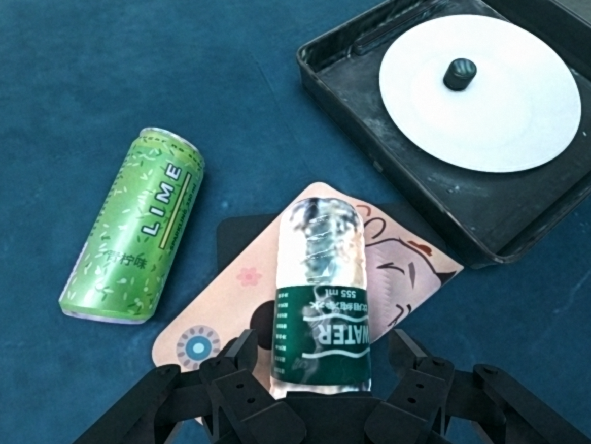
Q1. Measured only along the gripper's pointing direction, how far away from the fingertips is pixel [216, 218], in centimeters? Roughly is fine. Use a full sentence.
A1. The approach-axis offset between the TCP and pixel [216, 218] is 8 cm.

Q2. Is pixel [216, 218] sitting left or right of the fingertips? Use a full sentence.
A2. Pixel [216, 218] lies to the gripper's left.

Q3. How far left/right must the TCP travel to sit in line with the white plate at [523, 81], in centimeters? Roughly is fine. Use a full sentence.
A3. In the left-right direction, the white plate at [523, 81] is displaced from the claw by 23 cm right.

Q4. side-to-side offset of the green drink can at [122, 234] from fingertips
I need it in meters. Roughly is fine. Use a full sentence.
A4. The side offset from the fingertips to the green drink can at [122, 234] works out to 0.14 m left.

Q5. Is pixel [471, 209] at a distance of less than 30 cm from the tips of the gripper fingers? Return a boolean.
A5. True

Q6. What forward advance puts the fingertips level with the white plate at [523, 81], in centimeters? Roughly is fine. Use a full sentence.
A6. Moving straight along its axis, the tool tip reaches the level of the white plate at [523, 81] after 13 cm.

